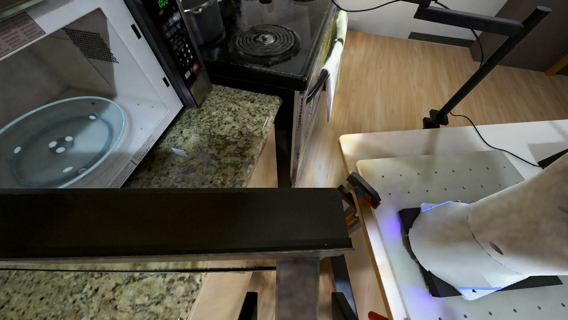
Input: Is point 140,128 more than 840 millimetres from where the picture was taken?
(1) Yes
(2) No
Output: 2
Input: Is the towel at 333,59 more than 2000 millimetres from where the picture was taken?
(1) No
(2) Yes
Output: 1
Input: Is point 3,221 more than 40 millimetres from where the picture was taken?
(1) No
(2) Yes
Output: 2
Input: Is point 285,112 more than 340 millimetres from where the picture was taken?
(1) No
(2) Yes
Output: 2
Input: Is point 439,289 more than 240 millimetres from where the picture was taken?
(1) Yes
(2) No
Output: 1
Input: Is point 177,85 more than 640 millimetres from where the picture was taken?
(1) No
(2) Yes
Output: 1
